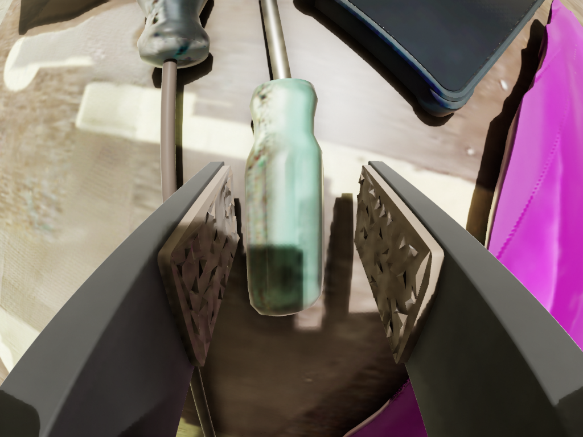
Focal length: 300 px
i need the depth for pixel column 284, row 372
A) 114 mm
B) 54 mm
A
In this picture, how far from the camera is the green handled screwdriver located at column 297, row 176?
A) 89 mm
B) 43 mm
A
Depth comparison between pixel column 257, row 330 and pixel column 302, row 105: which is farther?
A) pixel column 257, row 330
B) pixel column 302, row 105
A
